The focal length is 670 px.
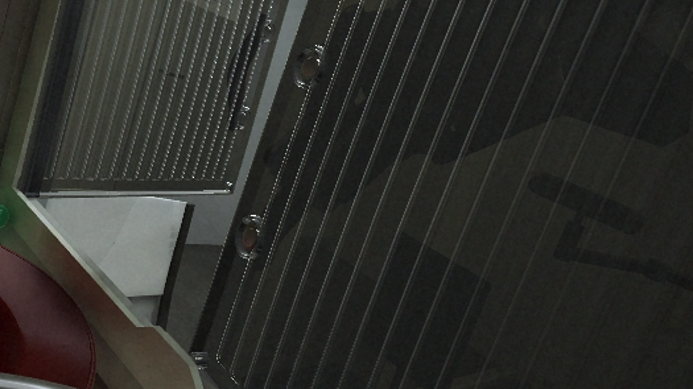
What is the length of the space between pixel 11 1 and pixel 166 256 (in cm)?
143.6

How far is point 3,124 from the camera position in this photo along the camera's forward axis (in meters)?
0.417

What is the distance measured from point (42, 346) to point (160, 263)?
4.981ft

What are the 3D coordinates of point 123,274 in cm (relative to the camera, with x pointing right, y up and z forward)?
(-57.5, -20.7, 170.8)

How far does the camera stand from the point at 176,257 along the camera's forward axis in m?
1.780

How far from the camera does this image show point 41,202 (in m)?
1.467

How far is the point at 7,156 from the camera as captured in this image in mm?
417

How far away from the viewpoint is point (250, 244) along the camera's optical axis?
0.893ft

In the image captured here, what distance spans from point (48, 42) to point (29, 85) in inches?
1.25

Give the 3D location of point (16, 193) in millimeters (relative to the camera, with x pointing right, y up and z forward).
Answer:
(-203, 1, 402)

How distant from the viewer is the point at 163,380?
0.933 feet

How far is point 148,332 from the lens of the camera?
29.4 centimetres

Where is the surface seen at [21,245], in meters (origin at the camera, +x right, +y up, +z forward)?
(-0.196, -0.031, 0.395)

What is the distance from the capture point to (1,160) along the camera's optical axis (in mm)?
424

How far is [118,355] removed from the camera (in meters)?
0.310
